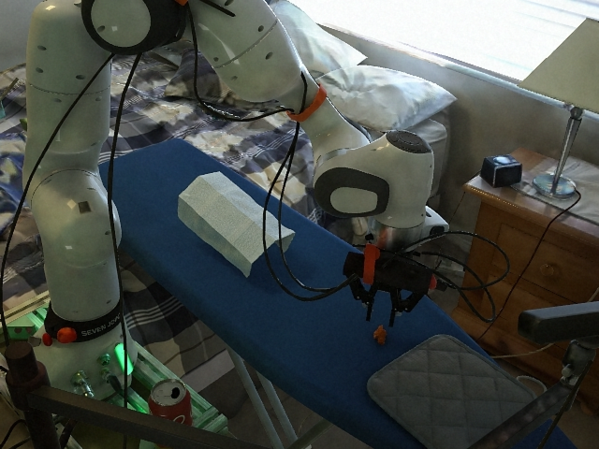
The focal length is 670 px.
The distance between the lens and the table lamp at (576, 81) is 5.9 feet.
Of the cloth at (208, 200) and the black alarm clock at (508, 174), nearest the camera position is the cloth.
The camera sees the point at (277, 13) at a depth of 9.2 feet.
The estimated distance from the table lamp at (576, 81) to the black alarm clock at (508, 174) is 1.3 feet.
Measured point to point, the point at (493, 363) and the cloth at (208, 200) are 2.0 feet apart.
